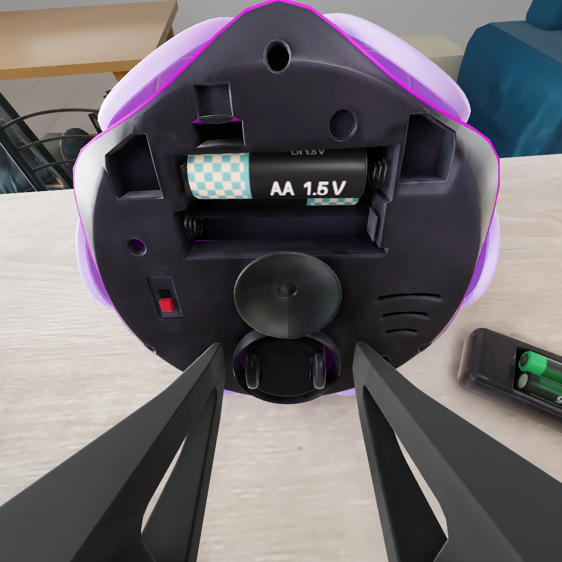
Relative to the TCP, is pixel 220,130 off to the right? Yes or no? No.
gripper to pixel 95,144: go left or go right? Left.
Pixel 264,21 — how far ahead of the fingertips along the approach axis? 0.6 centimeters.
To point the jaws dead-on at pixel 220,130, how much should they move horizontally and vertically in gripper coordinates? 2.0 centimeters to the left and 7.4 centimeters up.
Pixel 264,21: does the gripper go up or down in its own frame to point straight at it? Up.
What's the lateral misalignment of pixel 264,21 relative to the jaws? 0.7 centimeters to the left.
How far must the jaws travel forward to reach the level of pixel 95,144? 0.8 centimeters.
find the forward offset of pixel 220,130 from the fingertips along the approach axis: 1.2 centimeters.
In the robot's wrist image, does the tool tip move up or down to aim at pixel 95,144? Up.
